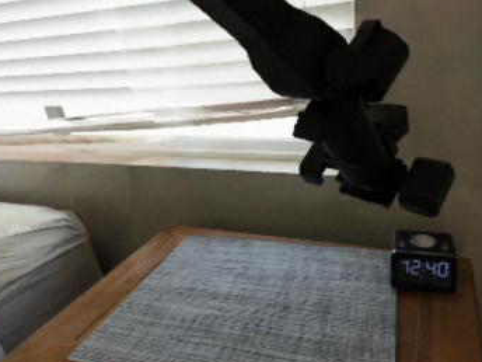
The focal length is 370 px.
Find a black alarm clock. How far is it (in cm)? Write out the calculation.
Pixel: (415, 271)
Opposite edges: (391, 260), (457, 264)
Span in the image = sqrt((457 - 391)**2 + (264 - 260)**2) = 66 px
True span ~ 9.8 cm
Depth = focal length * true span / span in the image = 370 * 9.8 / 66 = 54.9 cm
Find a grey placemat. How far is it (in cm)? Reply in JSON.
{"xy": [276, 337], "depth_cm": 52.2}
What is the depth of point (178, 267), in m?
0.702
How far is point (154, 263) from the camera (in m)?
0.722
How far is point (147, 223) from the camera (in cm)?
101.4
